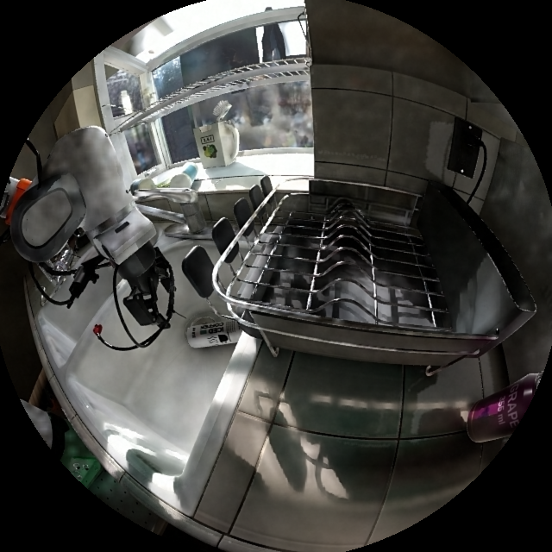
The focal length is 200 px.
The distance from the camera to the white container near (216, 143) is 56.8 cm.
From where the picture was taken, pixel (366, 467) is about 12.5 cm away.
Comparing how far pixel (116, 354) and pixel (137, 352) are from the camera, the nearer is pixel (116, 354).
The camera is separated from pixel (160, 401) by 35.3 cm.
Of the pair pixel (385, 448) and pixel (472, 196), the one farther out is pixel (472, 196).
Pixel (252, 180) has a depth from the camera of 47.3 cm.
